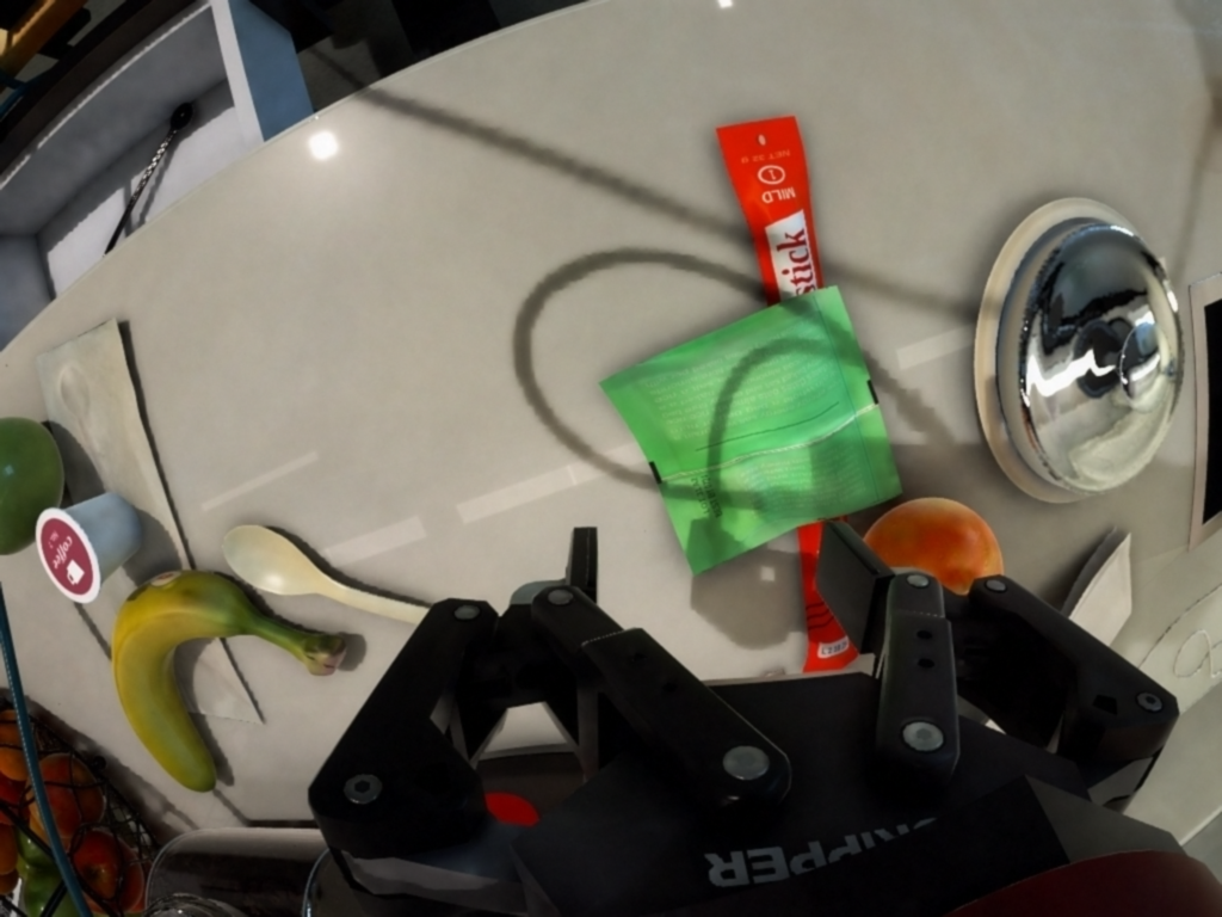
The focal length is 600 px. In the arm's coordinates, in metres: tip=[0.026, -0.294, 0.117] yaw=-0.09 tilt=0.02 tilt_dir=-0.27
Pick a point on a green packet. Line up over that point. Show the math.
Green packet: pixel (779, 417)
Going straight down, the gripper lands at: (672, 467)
Error right in the picture ≈ 0.038 m
Error up in the picture ≈ 0.025 m
Picture right, in the arm's axes = (cos(yaw), sin(yaw)) = (cos(-0.09), sin(-0.09)) = (0.996, -0.090)
Picture up, in the arm's axes = (-sin(yaw), cos(yaw)) = (0.090, 0.996)
Move = error right * picture right + error up * picture up = 0.038 * (0.996, -0.090) + 0.025 * (0.090, 0.996) = (0.040, 0.021) m
New position = tip + move = (0.026, -0.294) + (0.040, 0.021) = (0.066, -0.273) m
Length of the move = sqrt(0.040^2 + 0.021^2) = 0.045 m
Lined up before moving (within 0.02 m)? 0.045 >= 0.02, so no
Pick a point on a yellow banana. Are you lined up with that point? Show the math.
Yellow banana: pixel (170, 602)
Going straight down, the gripper lands at: (672, 467)
Error right in the picture ≈ -0.241 m
Error up in the picture ≈ -0.057 m
Picture right, in the arm's axes = (cos(yaw), sin(yaw)) = (cos(-0.09), sin(-0.09)) = (0.996, -0.090)
Picture up, in the arm's axes = (-sin(yaw), cos(yaw)) = (0.090, 0.996)
Move = error right * picture right + error up * picture up = -0.241 * (0.996, -0.090) + (-0.057) * (0.090, 0.996) = (-0.245, -0.035) m
New position = tip + move = (0.026, -0.294) + (-0.245, -0.035) = (-0.219, -0.329) m
Length of the move = sqrt((-0.245)^2 + (-0.035)^2) = 0.247 m
Lined up (within 0.02 m)? 0.247 >= 0.02, so no
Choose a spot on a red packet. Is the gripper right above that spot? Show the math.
Red packet: pixel (785, 203)
Going straight down, the gripper lands at: (672, 467)
Error right in the picture ≈ 0.042 m
Error up in the picture ≈ 0.107 m
Picture right, in the arm's axes = (cos(yaw), sin(yaw)) = (cos(-0.09), sin(-0.09)) = (0.996, -0.090)
Picture up, in the arm's axes = (-sin(yaw), cos(yaw)) = (0.090, 0.996)
Move = error right * picture right + error up * picture up = 0.042 * (0.996, -0.090) + 0.107 * (0.090, 0.996) = (0.051, 0.103) m
New position = tip + move = (0.026, -0.294) + (0.051, 0.103) = (0.077, -0.191) m
Length of the move = sqrt(0.051^2 + 0.103^2) = 0.115 m
Lined up (within 0.02 m)? 0.115 >= 0.02, so no
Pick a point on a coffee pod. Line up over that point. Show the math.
Coffee pod: pixel (62, 546)
Going straight down, the gripper lands at: (672, 467)
Error right in the picture ≈ -0.290 m
Error up in the picture ≈ -0.022 m
Picture right, in the arm's axes = (cos(yaw), sin(yaw)) = (cos(-0.09), sin(-0.09)) = (0.996, -0.090)
Picture up, in the arm's axes = (-sin(yaw), cos(yaw)) = (0.090, 0.996)
Move = error right * picture right + error up * picture up = -0.290 * (0.996, -0.090) + (-0.022) * (0.090, 0.996) = (-0.291, 0.004) m
New position = tip + move = (0.026, -0.294) + (-0.291, 0.004) = (-0.265, -0.290) m
Length of the move = sqrt((-0.291)^2 + 0.004^2) = 0.291 m
Lined up before moving (within 0.02 m)? 0.291 >= 0.02, so no
